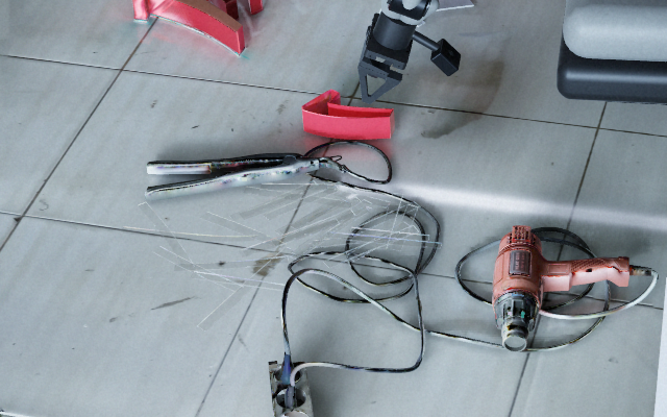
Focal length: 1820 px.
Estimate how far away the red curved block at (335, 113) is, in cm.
285.7
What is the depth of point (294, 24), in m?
3.080
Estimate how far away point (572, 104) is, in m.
2.849
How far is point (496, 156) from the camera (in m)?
2.754
